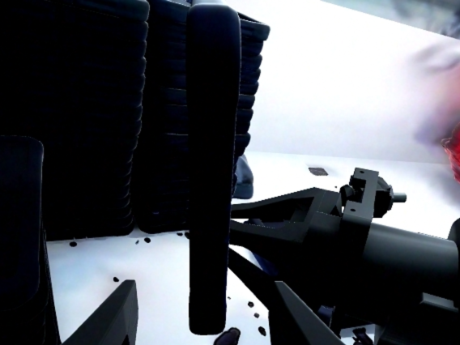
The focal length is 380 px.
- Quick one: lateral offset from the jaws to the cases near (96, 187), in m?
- left: 0.128 m
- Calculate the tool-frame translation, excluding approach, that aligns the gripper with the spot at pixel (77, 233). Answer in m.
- left: 0.163 m / down: 0.208 m
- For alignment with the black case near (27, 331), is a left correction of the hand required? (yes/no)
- yes
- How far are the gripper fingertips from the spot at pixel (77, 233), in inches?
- 16.2 in
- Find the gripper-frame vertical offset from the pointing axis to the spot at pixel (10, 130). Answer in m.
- down: 0.052 m
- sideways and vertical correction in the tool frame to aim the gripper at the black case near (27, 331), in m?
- left: 0.111 m / down: 0.113 m
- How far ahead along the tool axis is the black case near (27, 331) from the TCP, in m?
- 0.082 m
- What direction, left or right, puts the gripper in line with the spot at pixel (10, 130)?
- left
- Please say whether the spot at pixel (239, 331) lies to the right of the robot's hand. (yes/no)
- yes
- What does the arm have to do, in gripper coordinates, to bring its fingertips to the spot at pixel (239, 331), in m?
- right: 0.038 m / down: 0.264 m / forward: 0.207 m
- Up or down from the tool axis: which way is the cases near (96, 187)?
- down
